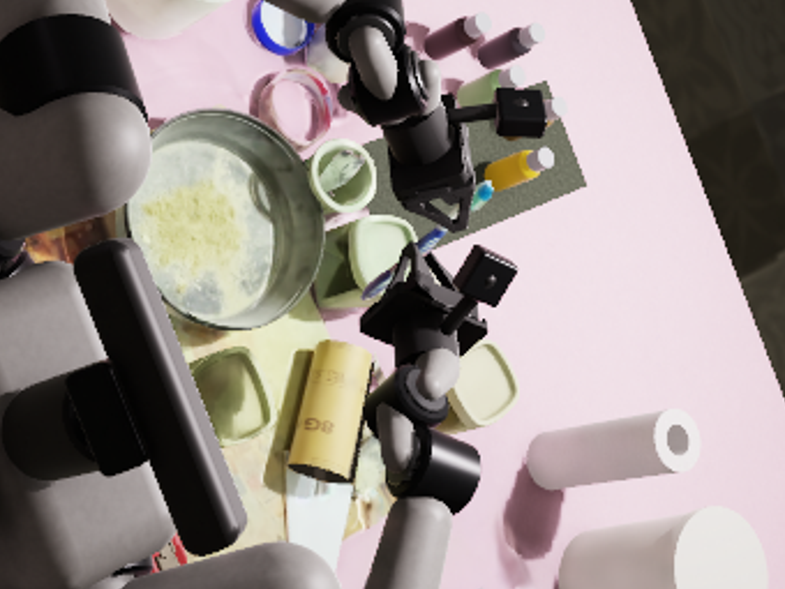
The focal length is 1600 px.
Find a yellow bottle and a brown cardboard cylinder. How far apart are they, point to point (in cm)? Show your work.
Yellow bottle: pixel (518, 174), depth ≈ 185.7 cm
Brown cardboard cylinder: pixel (326, 409), depth ≈ 163.8 cm
Gap in the image plane ≈ 33.0 cm
Depth gap = 185.7 − 163.8 = 21.9 cm
Straight-line distance = √(gap in the image plane² + depth gap²) = √(33.0² + 21.9²) = 39.6 cm
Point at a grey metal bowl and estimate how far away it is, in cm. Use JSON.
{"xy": [294, 259], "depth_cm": 168.8}
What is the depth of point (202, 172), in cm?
166.9
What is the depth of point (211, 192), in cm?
166.6
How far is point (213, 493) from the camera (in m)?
0.858
